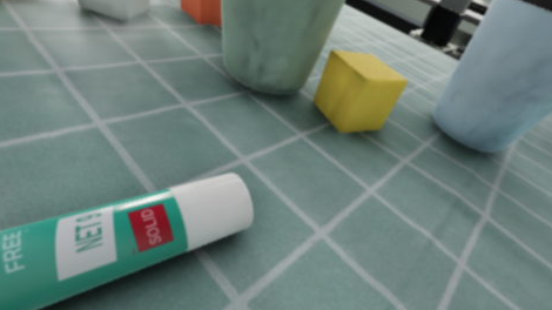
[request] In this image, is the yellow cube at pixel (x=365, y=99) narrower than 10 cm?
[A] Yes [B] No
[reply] [A]
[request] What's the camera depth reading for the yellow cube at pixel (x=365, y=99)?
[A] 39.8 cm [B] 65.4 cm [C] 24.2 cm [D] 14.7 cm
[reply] [D]
